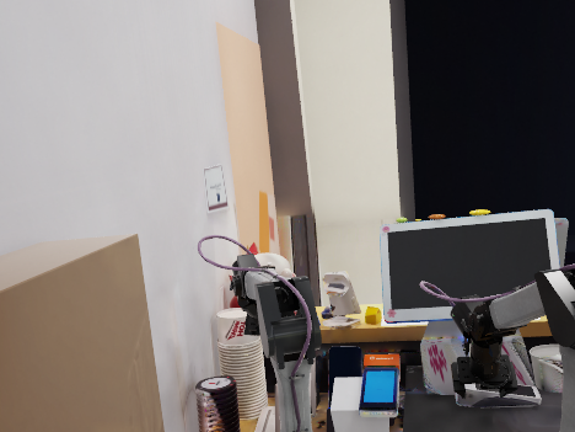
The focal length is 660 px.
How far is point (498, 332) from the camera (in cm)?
124.2
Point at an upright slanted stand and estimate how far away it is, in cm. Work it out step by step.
Pixel: (348, 303)
Edge pixels: (340, 272), (342, 329)
Apparent size = √((342 - 340)² + (329 - 272)²) = 57 px
True size ≈ 15.7 cm
Distance from the camera = focal length · true size / apparent size = 660 · 15.7 / 57 = 181.8 cm
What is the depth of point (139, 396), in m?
0.914
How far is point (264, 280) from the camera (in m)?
1.178
